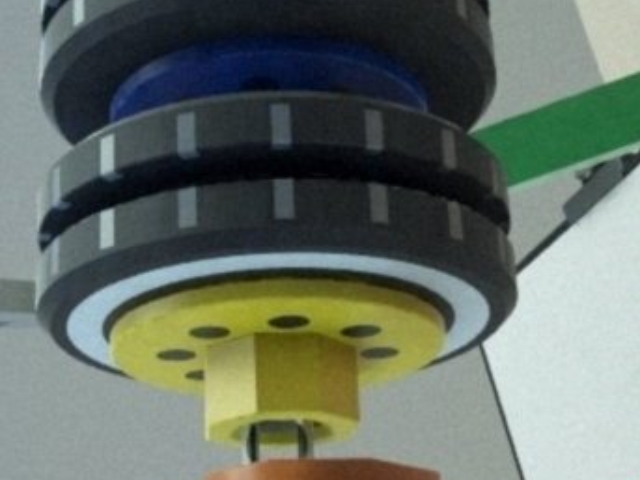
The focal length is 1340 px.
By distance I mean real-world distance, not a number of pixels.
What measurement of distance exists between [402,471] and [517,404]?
442 mm

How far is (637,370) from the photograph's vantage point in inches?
19.39

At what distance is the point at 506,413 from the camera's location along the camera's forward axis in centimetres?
56.5

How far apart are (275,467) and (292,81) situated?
0.088 meters

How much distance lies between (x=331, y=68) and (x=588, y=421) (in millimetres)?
351

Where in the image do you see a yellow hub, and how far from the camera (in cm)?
[280, 372], 18.8 cm

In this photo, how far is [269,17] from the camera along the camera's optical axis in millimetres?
188

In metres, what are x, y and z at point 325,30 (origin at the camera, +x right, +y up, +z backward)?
(0.001, 0.030, -0.192)

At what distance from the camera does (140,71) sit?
19.8cm

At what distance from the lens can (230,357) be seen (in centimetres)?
19.1

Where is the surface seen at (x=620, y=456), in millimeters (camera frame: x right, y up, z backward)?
(113, -82, -500)

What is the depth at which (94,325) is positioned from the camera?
0.642 ft

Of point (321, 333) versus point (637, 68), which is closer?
point (321, 333)

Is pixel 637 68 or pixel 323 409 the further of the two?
pixel 637 68

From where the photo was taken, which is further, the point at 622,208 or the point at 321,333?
the point at 622,208

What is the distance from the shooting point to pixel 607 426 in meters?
0.507

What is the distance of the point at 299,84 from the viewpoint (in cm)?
20.0

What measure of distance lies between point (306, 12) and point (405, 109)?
0.066 feet
